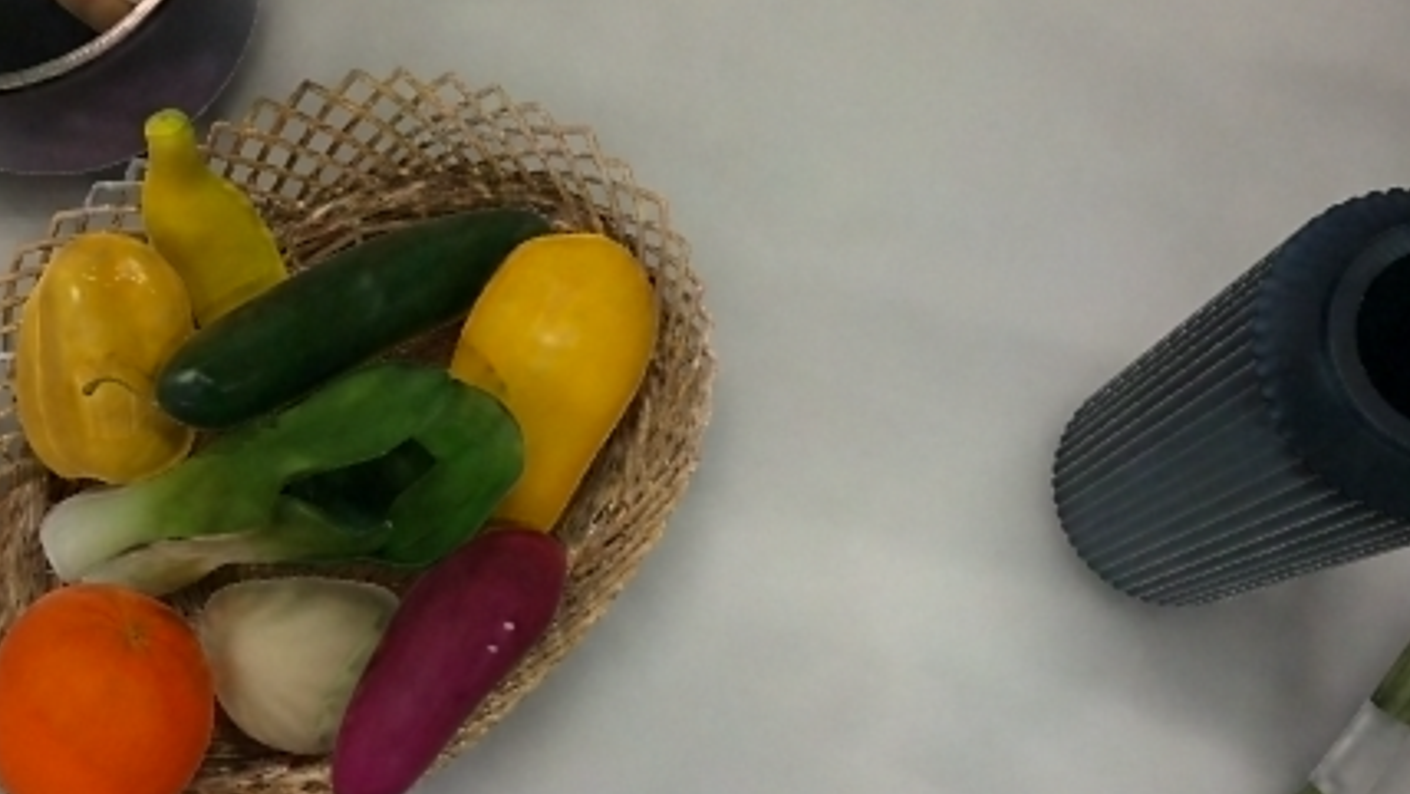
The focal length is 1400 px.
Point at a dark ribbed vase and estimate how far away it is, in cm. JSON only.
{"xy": [1187, 485], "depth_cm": 43.9}
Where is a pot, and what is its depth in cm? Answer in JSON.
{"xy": [93, 126], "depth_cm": 54.3}
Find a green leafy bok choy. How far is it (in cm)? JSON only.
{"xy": [423, 469], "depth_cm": 51.2}
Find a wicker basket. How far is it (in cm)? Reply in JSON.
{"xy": [644, 439], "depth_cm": 53.7}
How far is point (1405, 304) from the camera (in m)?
0.443
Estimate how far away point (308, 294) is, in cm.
49.3
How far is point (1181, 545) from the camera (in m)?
0.470
